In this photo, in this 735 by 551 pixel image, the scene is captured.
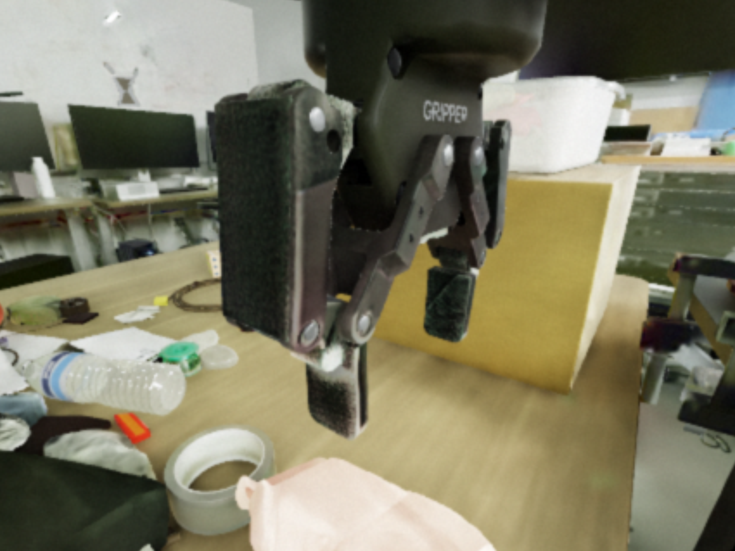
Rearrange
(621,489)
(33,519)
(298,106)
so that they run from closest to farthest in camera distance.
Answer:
1. (298,106)
2. (33,519)
3. (621,489)

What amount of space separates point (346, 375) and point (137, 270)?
1089mm

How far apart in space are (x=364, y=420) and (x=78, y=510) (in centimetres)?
23.3

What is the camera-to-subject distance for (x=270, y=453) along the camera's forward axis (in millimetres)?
342

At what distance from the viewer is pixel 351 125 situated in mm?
103

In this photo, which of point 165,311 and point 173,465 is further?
point 165,311

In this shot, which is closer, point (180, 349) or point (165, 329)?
point (180, 349)

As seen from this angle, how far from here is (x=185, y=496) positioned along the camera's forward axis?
0.294 m

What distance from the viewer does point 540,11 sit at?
0.379 feet

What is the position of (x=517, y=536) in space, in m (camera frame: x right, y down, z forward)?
(0.122, 0.217, 0.310)

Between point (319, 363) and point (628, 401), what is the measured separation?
0.525m

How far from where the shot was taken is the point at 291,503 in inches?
8.76

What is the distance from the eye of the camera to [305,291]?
0.088m

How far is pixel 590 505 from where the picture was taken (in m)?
0.341

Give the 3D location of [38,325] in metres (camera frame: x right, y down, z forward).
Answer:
(-0.611, 0.096, 0.690)

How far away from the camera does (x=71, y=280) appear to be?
93.8cm

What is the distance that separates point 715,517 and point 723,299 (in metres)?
0.273

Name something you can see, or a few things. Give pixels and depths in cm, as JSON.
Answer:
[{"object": "plastic bottle", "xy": [154, 379], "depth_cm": 42.5}, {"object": "tape roll", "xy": [213, 448], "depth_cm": 37.0}]
